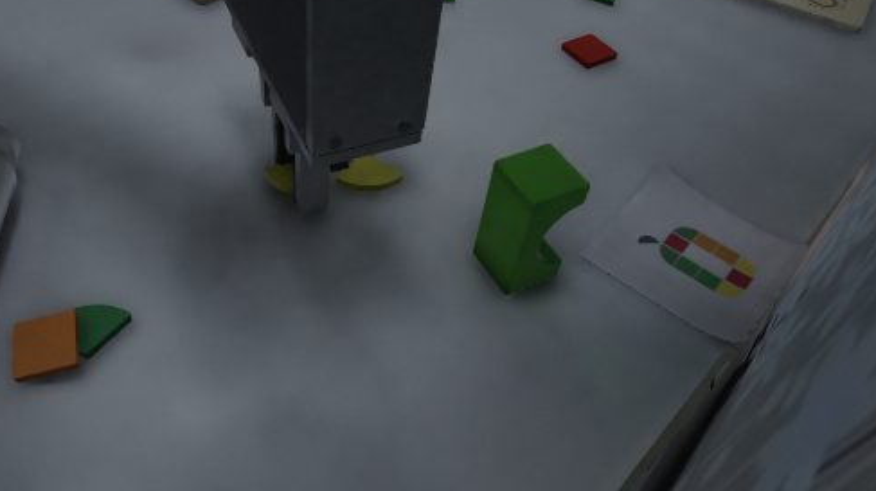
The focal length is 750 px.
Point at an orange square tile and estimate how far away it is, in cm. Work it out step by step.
Pixel: (36, 346)
Opposite edges: (12, 353), (78, 338)
Span in pixels = √((78 − 12)² + (353 − 338)²) = 68 px
Real span ≈ 2.7 cm
Depth = focal length × real span / span in pixels = 750 × 2.7 / 68 = 29.8 cm
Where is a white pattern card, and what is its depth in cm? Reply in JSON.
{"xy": [689, 238], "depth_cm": 37.8}
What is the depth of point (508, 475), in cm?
28.9
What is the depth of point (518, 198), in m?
0.311
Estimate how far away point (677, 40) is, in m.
0.504
